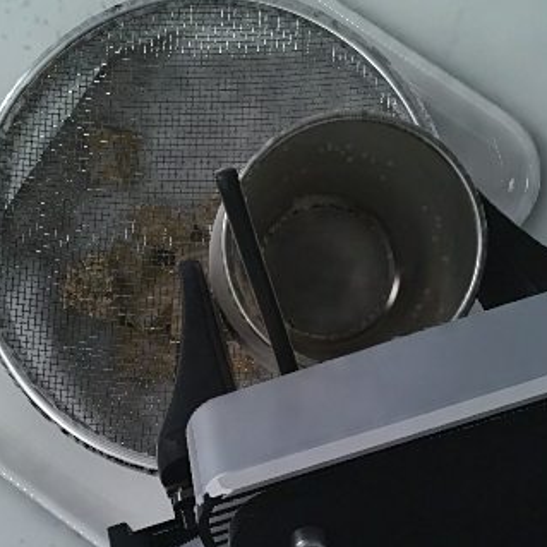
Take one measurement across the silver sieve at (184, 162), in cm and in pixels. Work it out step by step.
True size ≈ 18.7 cm
Edge pixels: (8, 373), (313, 8)
Size in pixels = √((313 − 8)² + (373 − 8)²) = 476 px
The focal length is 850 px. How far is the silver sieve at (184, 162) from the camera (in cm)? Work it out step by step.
Depth = focal length × true size / size in pixels = 850 × 18.7 / 476 = 33.4 cm
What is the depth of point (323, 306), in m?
0.282
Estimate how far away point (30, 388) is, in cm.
33.6
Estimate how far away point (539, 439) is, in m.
0.123
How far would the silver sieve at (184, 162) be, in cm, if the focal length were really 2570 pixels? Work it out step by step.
Depth = focal length × true size / size in pixels = 2570 × 18.7 / 476 = 101.0 cm
